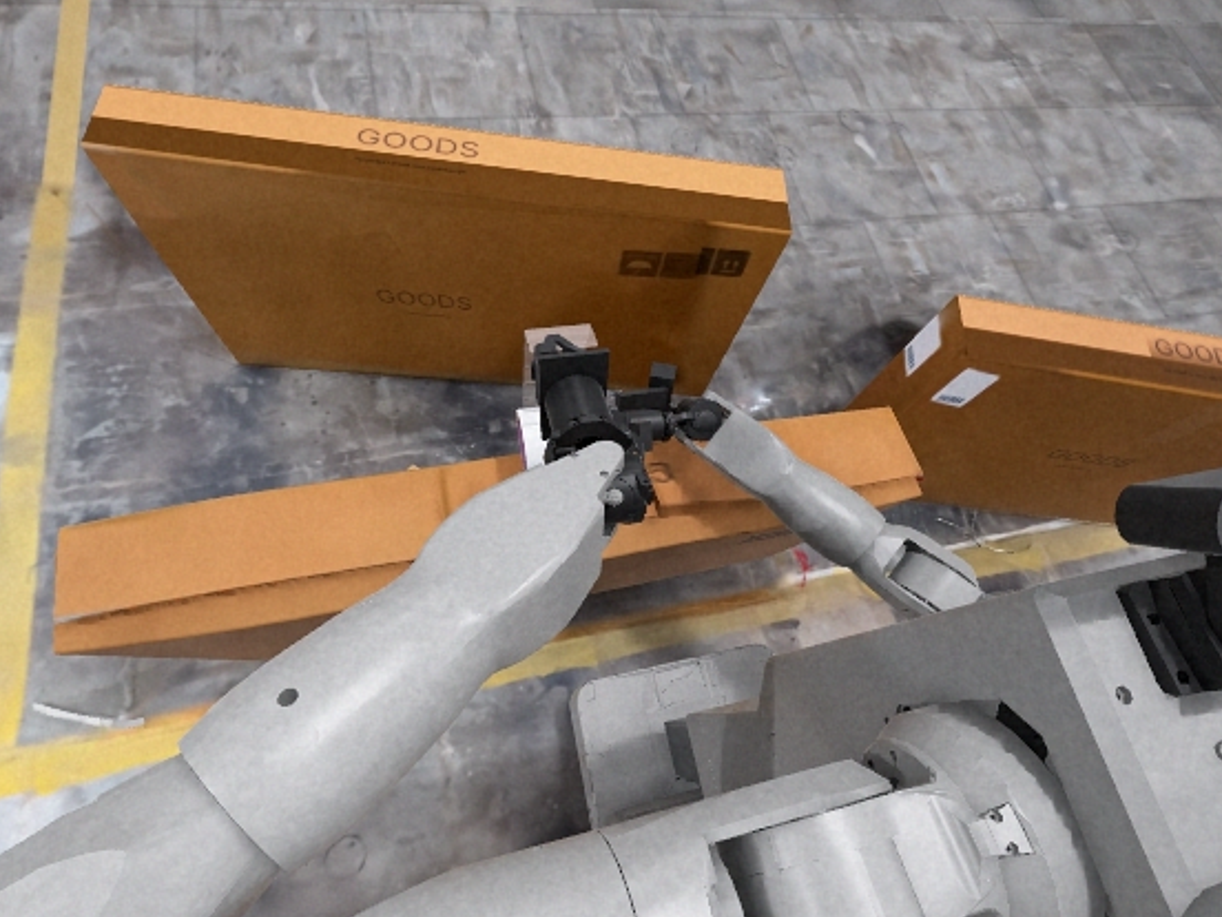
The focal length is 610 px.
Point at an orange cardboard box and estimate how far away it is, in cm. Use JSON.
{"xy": [463, 262], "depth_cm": 140.4}
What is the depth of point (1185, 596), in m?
0.33
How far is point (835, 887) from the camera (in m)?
0.33
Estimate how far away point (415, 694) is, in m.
0.35
